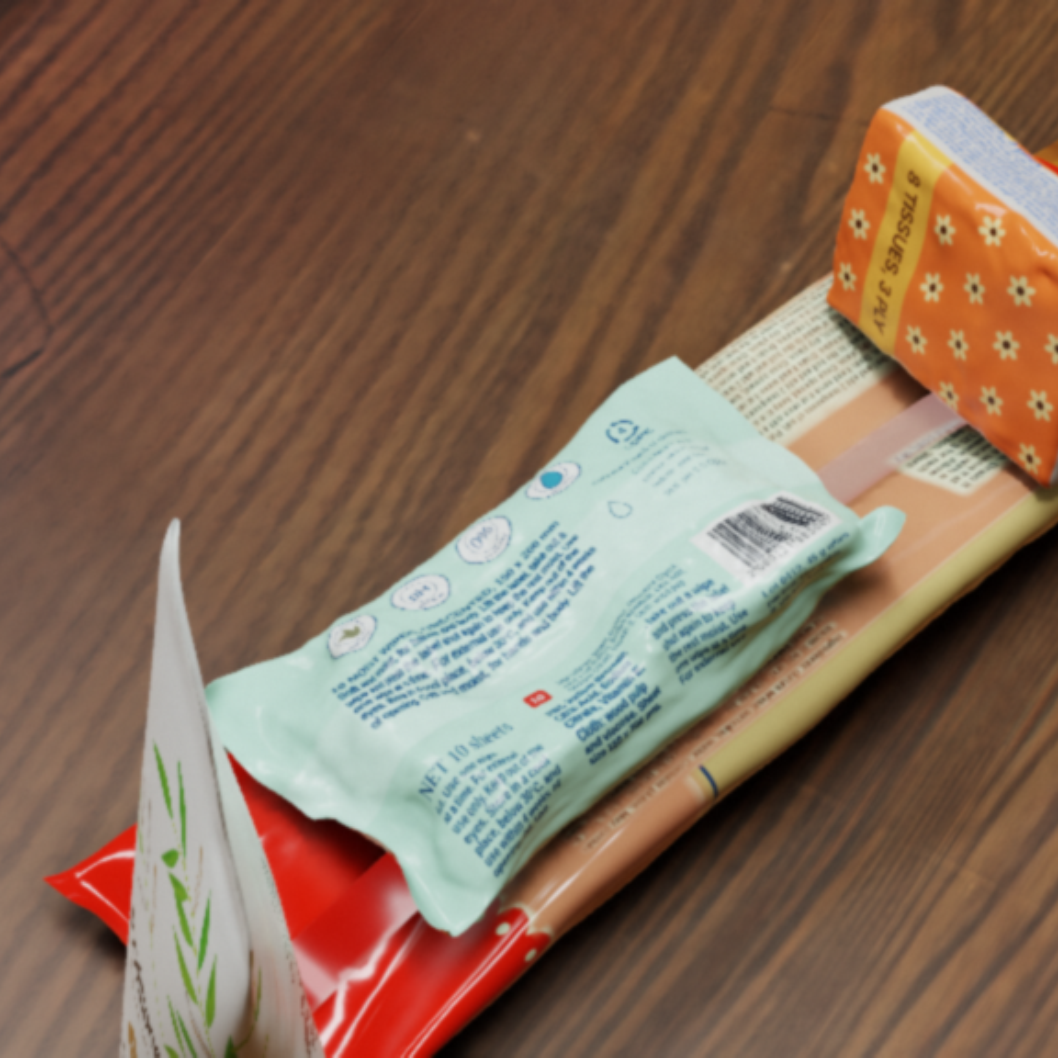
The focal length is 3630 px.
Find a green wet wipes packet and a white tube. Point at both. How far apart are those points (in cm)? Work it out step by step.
Green wet wipes packet: pixel (726, 559), depth ≈ 70.5 cm
White tube: pixel (177, 996), depth ≈ 53.2 cm
Gap across the image ≈ 10.8 cm
Depth gap = 70.5 - 53.2 = 17.3 cm
Distance = √(gap across the image² + depth gap²) = √(10.8² + 17.3²) = 20.4 cm
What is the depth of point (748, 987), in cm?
71.9
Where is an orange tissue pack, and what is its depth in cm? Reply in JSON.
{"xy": [968, 247], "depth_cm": 73.2}
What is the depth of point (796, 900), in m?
0.73
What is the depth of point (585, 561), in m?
0.72
